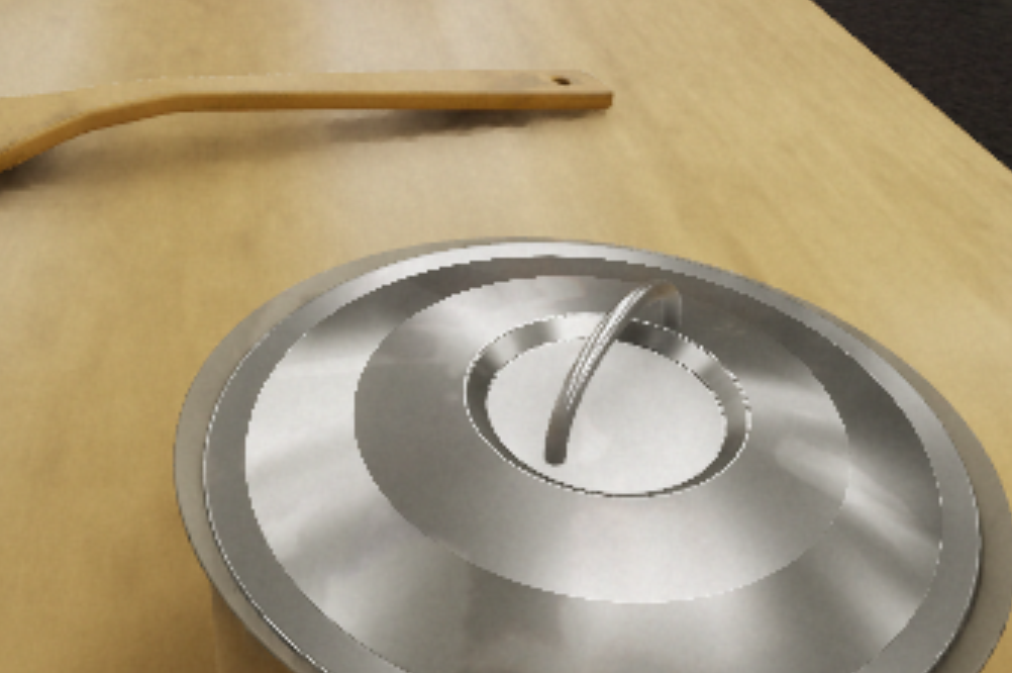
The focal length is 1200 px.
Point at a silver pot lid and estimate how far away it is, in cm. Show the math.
Position in the image: (377, 477)
Edge pixels: (203, 445), (978, 574)
Size in the image = √((978 - 203)² + (574 - 445)²) = 786 px
Actual size ≈ 10.6 cm
Distance = focal length × actual size / size in the image = 1200 × 10.6 / 786 = 16.2 cm
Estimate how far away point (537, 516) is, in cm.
15.2
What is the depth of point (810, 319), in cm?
21.1
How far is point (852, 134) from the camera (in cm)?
45.7
